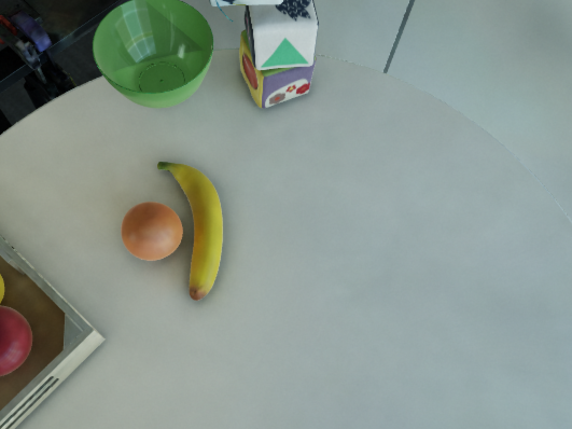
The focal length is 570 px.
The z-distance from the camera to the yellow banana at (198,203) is 695 mm.
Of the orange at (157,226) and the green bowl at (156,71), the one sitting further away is the green bowl.
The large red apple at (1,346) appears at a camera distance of 581 mm.
